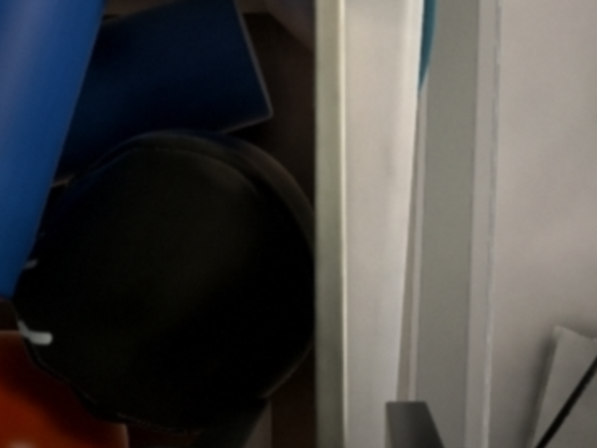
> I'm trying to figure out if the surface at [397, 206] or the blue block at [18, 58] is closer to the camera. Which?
the blue block at [18, 58]
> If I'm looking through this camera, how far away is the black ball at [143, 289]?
approximately 4.7 in
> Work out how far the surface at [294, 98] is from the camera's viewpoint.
approximately 6.8 in
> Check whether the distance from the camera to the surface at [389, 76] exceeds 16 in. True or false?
false
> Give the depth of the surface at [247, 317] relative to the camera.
approximately 4.8 in
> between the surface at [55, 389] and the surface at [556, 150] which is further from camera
the surface at [556, 150]
